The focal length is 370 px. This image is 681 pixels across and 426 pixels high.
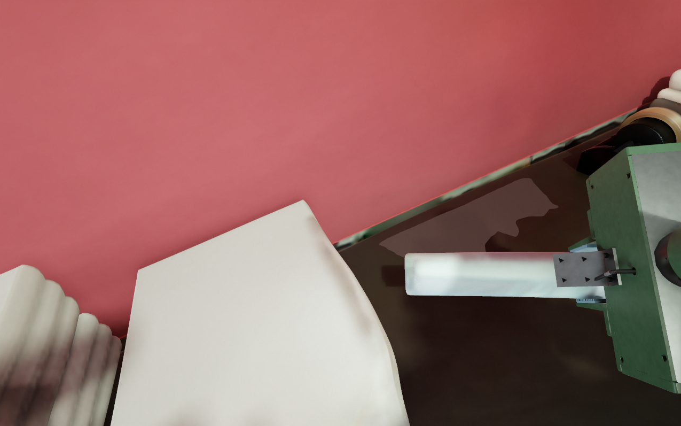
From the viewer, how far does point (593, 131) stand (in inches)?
31.29

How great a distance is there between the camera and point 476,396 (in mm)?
427

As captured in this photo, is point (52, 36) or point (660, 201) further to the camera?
point (52, 36)

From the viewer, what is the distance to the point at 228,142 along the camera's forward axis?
49.0 cm

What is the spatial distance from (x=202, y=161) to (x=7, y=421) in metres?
0.323

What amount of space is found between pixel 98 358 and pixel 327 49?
0.510 metres

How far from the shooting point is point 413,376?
1.485 ft

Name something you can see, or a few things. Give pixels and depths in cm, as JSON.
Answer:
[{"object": "towel pack", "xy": [92, 350], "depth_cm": 49.3}, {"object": "flat irregular sheet", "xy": [452, 225], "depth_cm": 62.5}]

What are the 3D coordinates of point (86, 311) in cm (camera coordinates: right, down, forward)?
(-37.6, 14.6, 54.4)

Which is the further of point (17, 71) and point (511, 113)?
point (511, 113)

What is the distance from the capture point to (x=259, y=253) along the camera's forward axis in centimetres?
49.4

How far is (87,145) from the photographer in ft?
1.396

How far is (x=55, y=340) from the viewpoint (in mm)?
436

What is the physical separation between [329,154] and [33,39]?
357 millimetres

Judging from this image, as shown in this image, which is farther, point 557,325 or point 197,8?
point 557,325

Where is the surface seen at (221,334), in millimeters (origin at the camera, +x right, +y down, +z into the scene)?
(-132, 134, 408)

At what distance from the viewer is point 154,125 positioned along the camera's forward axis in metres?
0.442

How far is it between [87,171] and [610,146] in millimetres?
773
